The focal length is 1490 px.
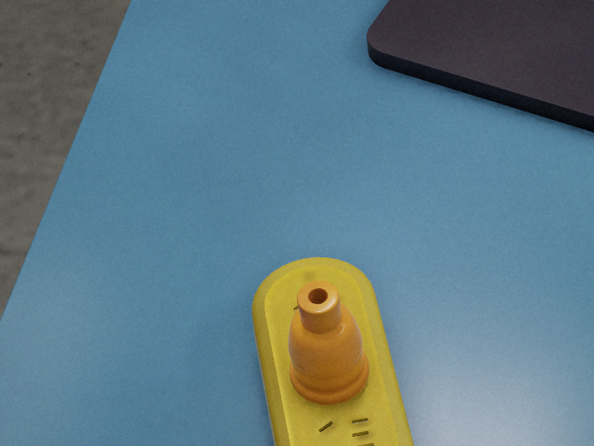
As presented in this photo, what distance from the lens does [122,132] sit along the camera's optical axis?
0.806 m

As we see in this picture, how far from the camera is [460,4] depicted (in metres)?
0.826

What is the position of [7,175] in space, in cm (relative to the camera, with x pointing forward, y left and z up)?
(199.7, 38.7, 6.4)

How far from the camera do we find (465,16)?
2.688ft

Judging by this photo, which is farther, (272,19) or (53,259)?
(272,19)

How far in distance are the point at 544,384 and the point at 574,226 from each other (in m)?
0.095

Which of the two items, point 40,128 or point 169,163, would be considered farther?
point 40,128

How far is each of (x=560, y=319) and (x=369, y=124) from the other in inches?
6.31

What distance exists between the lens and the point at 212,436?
67.2 cm

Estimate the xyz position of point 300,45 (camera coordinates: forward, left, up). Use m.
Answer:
(0.836, -0.002, 0.100)

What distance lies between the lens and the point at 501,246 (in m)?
0.726

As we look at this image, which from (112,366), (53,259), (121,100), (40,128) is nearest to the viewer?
(112,366)

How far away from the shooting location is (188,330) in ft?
2.339

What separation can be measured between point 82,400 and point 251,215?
0.132 m

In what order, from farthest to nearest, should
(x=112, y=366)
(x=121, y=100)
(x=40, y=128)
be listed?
(x=40, y=128) → (x=121, y=100) → (x=112, y=366)

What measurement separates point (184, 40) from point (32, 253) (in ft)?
0.547

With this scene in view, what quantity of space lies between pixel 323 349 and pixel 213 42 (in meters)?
0.283

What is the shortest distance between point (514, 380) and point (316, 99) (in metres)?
0.210

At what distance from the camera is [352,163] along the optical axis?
0.773 meters

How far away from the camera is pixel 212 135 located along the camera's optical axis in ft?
2.616

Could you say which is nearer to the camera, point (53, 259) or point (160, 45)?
point (53, 259)

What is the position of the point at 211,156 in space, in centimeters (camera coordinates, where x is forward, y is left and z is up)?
(78.7, 4.5, 3.5)

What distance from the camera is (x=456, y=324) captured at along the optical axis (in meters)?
0.698
